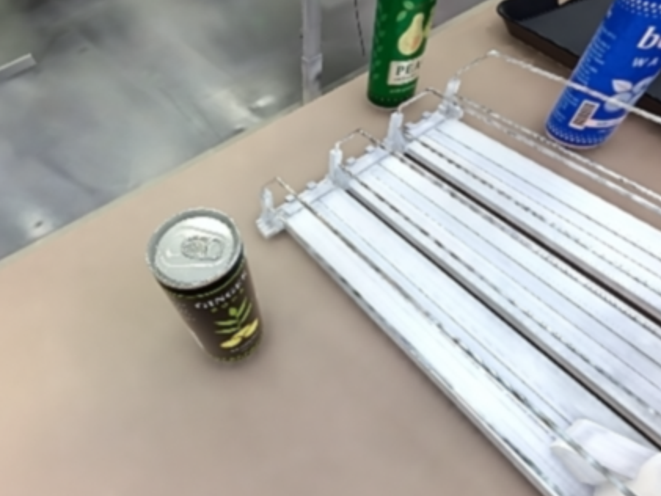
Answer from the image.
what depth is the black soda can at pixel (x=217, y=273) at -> About 18.7 centimeters from the camera.
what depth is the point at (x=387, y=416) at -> About 26.3 centimeters from the camera.
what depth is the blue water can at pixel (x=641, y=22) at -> About 32.6 centimeters from the camera.
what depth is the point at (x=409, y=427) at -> About 26.1 centimeters from the camera.
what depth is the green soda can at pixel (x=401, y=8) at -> About 36.1 centimeters from the camera.
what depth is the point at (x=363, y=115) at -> About 44.5 centimeters from the camera.
